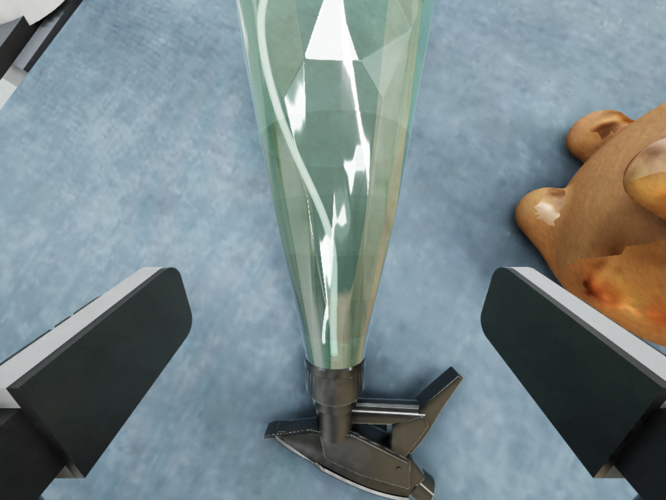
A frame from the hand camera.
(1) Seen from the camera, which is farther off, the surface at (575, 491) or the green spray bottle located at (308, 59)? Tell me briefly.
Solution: The surface at (575, 491), by depth.
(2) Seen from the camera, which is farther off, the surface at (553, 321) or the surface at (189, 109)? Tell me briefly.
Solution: The surface at (189, 109), by depth.
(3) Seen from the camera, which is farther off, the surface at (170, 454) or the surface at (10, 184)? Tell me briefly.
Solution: The surface at (10, 184), by depth.
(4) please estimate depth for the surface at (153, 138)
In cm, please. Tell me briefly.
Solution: 17.3 cm.
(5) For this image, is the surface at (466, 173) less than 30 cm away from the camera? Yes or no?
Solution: Yes.
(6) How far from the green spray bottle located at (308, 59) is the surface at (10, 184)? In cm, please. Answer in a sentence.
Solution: That's roughly 22.3 cm.
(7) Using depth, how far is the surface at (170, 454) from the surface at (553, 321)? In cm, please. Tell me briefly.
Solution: ~19.8 cm
